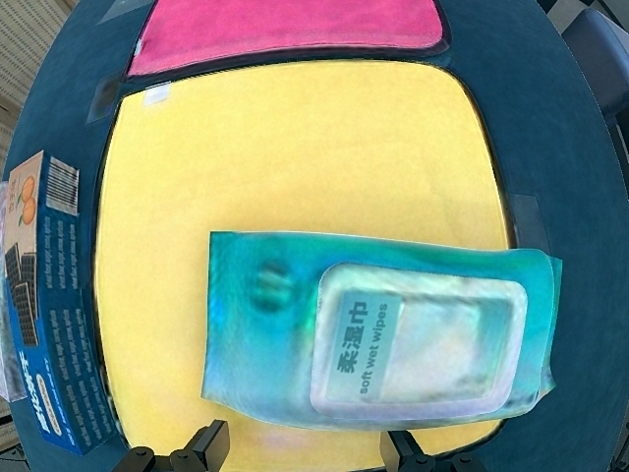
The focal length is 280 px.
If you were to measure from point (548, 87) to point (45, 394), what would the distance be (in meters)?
0.493

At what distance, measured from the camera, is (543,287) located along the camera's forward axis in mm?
111

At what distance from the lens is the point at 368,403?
10.1 centimetres

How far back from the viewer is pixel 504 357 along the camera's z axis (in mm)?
103

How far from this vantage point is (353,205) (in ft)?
0.541

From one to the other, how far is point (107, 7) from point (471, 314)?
0.489 metres

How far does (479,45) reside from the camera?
0.193 m

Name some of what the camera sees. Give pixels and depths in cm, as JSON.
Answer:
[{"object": "teal wet wipes pack", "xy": [324, 357], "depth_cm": 10.5}]

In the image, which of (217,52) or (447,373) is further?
(217,52)

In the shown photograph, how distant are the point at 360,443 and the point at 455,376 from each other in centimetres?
8.5

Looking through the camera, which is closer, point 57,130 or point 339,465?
point 339,465

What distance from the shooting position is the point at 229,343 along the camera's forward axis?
127 millimetres

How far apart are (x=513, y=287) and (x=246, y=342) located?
12.6 cm

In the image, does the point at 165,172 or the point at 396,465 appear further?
the point at 165,172

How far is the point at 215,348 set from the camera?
133 mm

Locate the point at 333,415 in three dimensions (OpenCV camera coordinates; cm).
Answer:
(0.8, 7.4, 10.1)

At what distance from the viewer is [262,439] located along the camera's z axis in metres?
0.142

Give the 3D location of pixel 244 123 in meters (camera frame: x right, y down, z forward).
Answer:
(-0.047, -0.075, 0.174)
